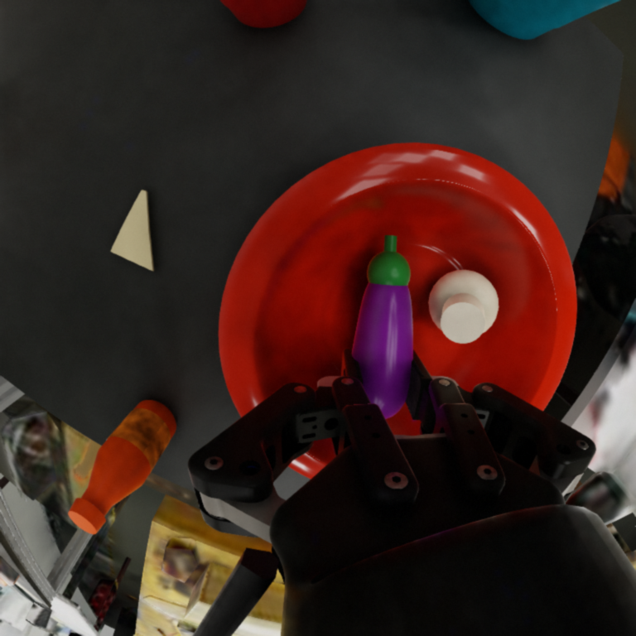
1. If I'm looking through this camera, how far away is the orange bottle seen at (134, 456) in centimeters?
About 14.9 centimetres.
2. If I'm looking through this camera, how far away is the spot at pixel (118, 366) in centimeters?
About 19.3 centimetres.
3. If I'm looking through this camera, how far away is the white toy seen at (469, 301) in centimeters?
About 13.6 centimetres.
